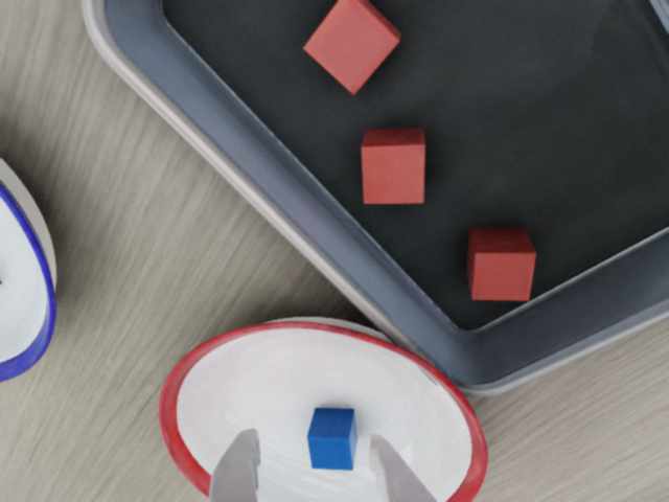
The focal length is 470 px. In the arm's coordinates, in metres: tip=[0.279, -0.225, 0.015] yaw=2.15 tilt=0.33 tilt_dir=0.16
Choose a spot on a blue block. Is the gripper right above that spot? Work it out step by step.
Blue block: pixel (331, 436)
Spot straight below the gripper: (337, 354)
Error right in the picture ≈ 0.000 m
Error up in the picture ≈ -0.035 m
Picture right, in the arm's axes = (cos(yaw), sin(yaw)) = (cos(2.15), sin(2.15)) = (-0.547, 0.837)
Picture up, in the arm's axes = (-sin(yaw), cos(yaw)) = (-0.837, -0.547)
Move = error right × picture right + error up × picture up = 0.000 × (-0.547, 0.837) + (-0.035) × (-0.837, -0.547) = (0.029, 0.019) m
Target = tip + move = (0.279, -0.225) + (0.029, 0.019) = (0.308, -0.206) m
Distance to move = √(0.029² + 0.019²) = 0.035 m
Lined up (within 0.02 m)? 0.035 ≥ 0.02, so no
